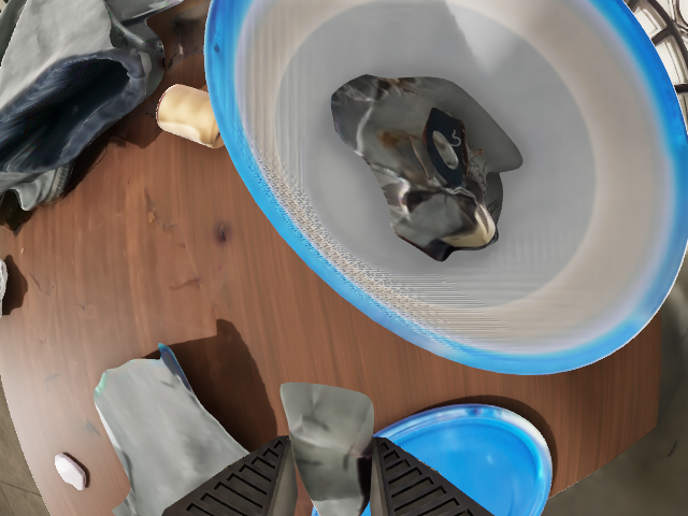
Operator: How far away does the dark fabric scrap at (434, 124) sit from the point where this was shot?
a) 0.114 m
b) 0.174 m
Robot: b) 0.174 m
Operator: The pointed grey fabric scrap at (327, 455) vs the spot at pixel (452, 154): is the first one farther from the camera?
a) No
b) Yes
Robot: a) No
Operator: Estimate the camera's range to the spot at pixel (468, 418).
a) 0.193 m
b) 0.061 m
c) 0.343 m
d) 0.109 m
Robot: a) 0.193 m
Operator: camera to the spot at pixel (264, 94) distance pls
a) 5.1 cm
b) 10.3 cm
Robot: b) 10.3 cm
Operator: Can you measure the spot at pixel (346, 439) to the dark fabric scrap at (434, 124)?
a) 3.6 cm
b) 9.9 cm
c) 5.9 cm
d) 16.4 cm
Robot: d) 16.4 cm
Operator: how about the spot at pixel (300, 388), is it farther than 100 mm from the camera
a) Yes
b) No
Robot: b) No
